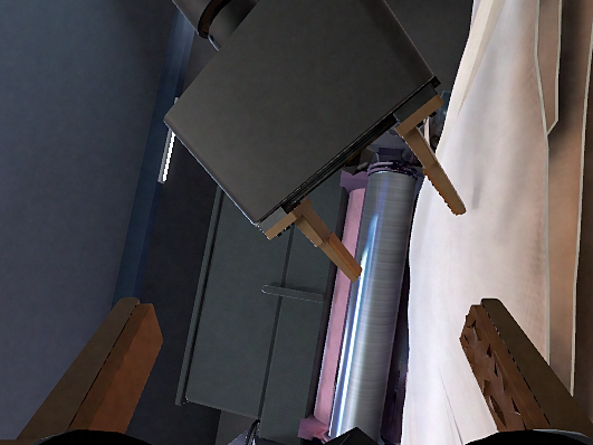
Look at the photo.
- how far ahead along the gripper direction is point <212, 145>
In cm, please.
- The gripper's remaining advance to be level with point <212, 145> is 17.1 centimetres.
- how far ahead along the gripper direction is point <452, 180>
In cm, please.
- The gripper's remaining advance to be level with point <452, 180> is 26.7 centimetres.
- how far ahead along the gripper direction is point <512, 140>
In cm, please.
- The gripper's remaining advance to be level with point <512, 140> is 8.2 centimetres.
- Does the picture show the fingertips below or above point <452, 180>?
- In the picture, the fingertips are below point <452, 180>.
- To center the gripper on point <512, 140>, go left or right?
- Point <512, 140> lies to the gripper's right.
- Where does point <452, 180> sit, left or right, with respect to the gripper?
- Relative to the gripper, point <452, 180> is on the right.
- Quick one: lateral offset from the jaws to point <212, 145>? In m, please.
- Measured sideways from the fingers, the position of point <212, 145> is 0.060 metres left.
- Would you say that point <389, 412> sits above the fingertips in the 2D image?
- No.
